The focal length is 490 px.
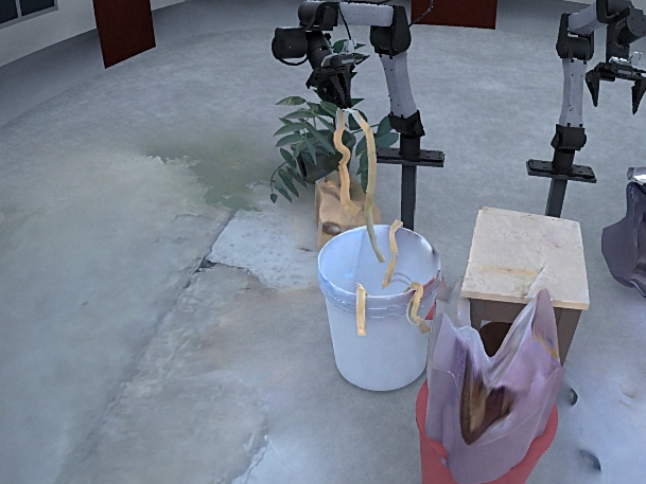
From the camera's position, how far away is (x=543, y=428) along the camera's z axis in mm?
774

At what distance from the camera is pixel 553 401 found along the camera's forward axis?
2.474ft

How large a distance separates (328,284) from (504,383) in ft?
1.590

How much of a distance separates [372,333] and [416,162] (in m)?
0.541

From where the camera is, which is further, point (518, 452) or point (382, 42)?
point (382, 42)

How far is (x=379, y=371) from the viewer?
1.225 metres

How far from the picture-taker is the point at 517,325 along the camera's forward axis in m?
0.862

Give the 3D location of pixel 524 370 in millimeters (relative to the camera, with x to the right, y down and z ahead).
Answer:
(346, 221, 773)

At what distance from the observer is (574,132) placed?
47.47 inches

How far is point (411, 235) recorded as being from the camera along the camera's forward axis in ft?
4.200

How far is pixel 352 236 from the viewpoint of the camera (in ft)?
4.345

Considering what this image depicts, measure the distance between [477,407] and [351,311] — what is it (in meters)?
0.403

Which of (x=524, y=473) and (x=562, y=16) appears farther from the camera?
(x=562, y=16)

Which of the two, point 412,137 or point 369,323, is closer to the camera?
point 369,323

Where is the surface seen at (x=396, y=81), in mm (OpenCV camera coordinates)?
(184, -432, 1247)

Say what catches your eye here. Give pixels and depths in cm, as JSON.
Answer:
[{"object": "long winding strip", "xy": [349, 209], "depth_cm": 121.0}, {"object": "plastic bag", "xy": [525, 376], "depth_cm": 76.4}]

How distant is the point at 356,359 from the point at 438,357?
17.62 inches

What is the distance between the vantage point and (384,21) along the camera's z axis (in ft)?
3.683
